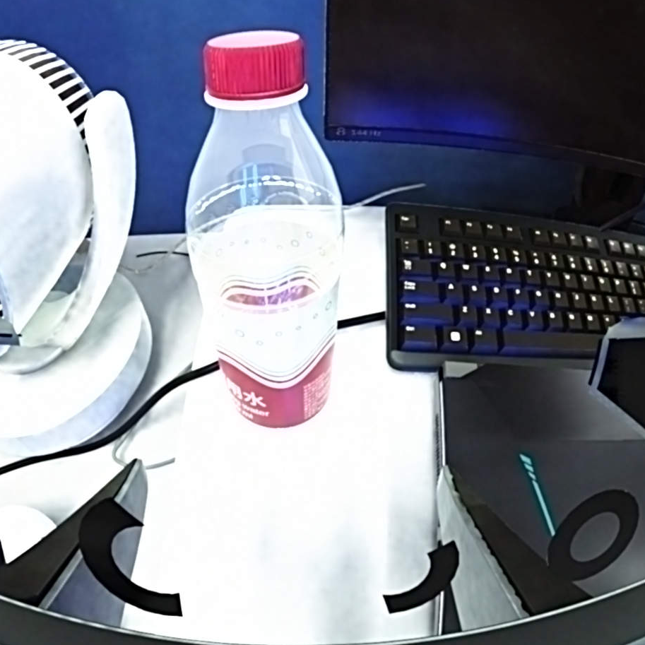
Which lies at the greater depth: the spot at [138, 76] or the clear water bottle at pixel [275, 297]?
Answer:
The spot at [138, 76].
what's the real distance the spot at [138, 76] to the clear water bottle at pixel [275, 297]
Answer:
35.5cm.
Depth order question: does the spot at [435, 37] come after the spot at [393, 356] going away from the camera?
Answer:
No.
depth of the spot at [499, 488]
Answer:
21.4cm.
